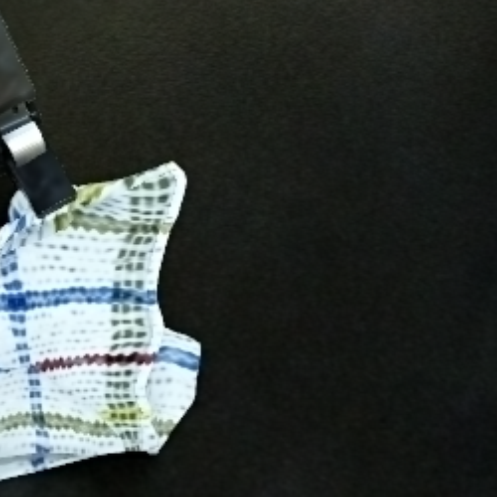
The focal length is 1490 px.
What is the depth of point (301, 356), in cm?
71.6
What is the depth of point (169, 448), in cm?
66.8
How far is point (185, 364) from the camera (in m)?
0.70
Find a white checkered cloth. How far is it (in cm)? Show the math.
Pixel: (22, 338)
Opposite edges: (13, 197), (64, 463)
Span in pixels = √((64 − 13)² + (463 − 197)²) = 271 px
Physical span ≈ 12.1 cm
Depth = focal length × physical span / span in pixels = 1490 × 12.1 / 271 = 66.5 cm
